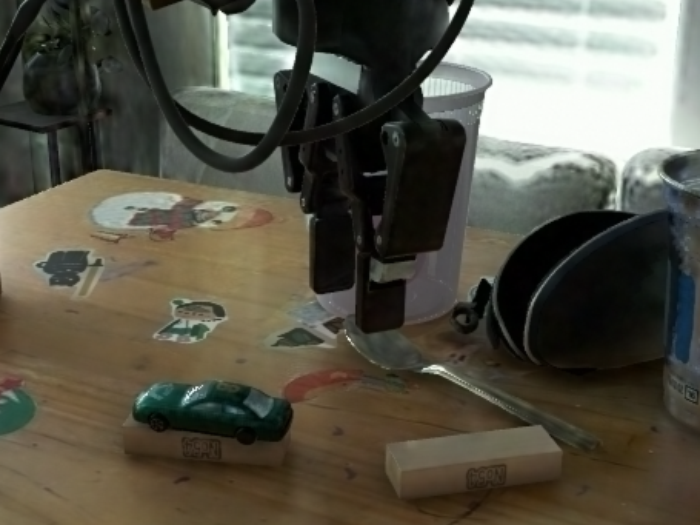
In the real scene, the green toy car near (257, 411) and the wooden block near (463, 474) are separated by 9.6 cm, point to point.
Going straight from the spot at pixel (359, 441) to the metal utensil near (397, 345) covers 9.8 cm.
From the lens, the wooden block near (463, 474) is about 48.7 cm away.
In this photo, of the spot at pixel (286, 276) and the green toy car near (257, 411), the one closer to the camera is the green toy car near (257, 411).
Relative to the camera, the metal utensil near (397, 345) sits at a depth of 61.9 cm.
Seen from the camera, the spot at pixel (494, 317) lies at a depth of 61.0 cm.
